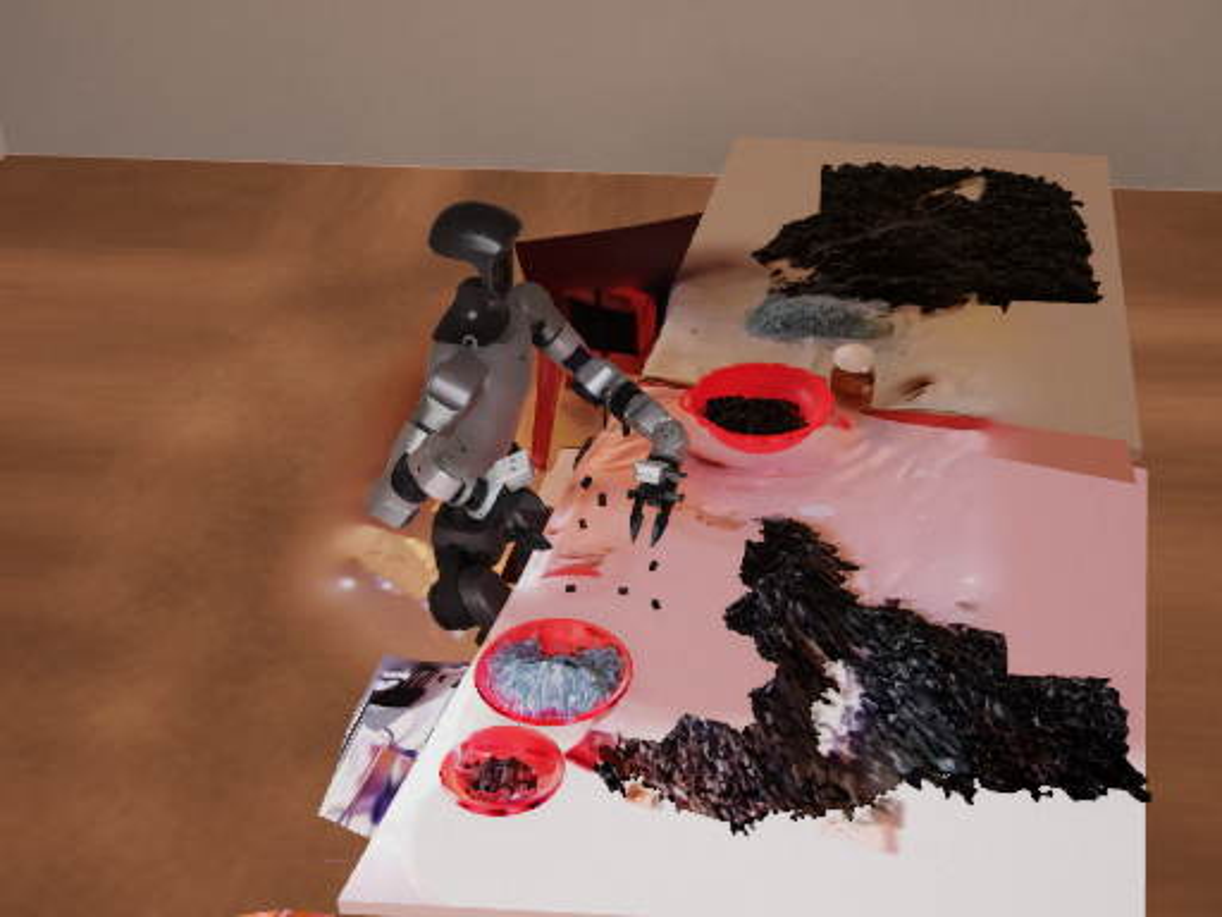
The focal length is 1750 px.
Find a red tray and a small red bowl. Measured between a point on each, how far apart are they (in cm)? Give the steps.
Red tray: pixel (564, 631), depth ≈ 263.7 cm
Small red bowl: pixel (509, 746), depth ≈ 244.1 cm
Gap in the image plane ≈ 15.8 cm
Depth gap = 263.7 - 244.1 = 19.6 cm
Total distance = sqrt(gap in the image plane^2 + depth gap^2) = sqrt(15.8^2 + 19.6^2) = 25.2 cm
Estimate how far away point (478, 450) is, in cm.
270.9
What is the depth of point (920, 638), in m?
2.58
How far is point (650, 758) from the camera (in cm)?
241.0
